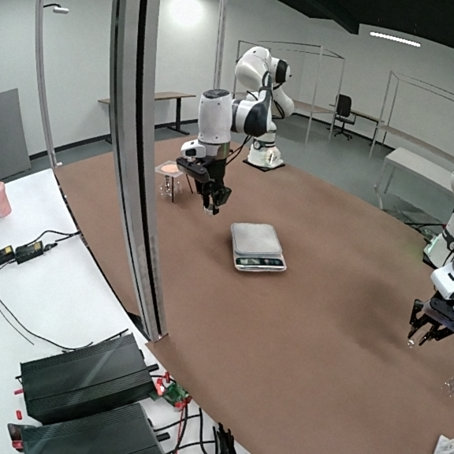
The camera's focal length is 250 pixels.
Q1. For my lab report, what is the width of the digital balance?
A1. 14.8 centimeters

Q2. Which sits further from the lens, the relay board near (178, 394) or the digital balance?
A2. the digital balance

